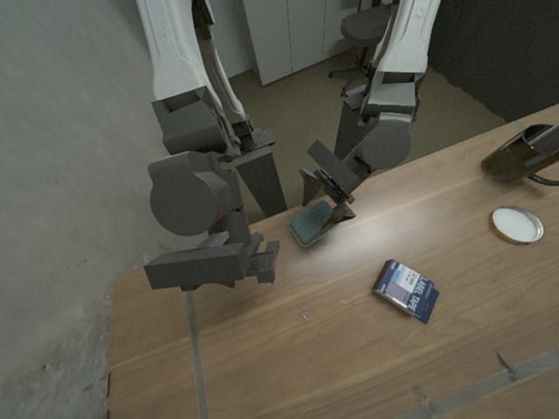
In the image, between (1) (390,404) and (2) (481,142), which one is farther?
(2) (481,142)

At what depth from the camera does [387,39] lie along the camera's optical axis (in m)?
0.42

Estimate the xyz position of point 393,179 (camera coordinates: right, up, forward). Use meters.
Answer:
(0.329, 0.087, 0.499)

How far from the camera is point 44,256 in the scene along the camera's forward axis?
0.39 metres

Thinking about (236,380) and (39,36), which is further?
(39,36)

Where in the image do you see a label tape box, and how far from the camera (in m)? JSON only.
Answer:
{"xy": [415, 293], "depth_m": 0.354}

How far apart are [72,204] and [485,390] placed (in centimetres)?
101.8

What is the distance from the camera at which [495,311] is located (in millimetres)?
352

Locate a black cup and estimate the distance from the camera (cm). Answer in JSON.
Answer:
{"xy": [502, 164], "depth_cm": 42.1}

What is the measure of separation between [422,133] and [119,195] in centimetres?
218.4

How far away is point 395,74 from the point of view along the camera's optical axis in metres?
0.26

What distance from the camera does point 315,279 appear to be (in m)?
0.43

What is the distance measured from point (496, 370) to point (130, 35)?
2247mm

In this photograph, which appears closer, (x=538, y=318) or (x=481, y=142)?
(x=538, y=318)

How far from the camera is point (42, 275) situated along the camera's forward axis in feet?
1.23

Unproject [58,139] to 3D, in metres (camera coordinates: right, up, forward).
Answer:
(-0.647, 0.206, 0.505)

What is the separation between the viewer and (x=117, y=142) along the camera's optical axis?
2.361ft

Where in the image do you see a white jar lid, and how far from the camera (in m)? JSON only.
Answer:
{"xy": [504, 226], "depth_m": 0.407}

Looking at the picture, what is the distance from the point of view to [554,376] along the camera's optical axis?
30.6 centimetres

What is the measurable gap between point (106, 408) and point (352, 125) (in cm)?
109.9
